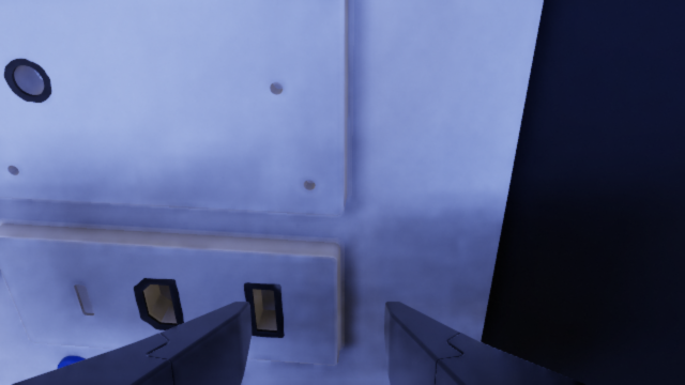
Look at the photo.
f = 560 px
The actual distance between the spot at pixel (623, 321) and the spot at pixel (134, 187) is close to 171 mm.
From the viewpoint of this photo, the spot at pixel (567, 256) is 184 mm away.
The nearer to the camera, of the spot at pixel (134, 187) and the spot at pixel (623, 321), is the spot at pixel (134, 187).
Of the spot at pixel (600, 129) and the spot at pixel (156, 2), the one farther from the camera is the spot at pixel (600, 129).
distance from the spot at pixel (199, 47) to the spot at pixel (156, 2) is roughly 14 mm
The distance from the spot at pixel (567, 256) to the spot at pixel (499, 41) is 80 mm.
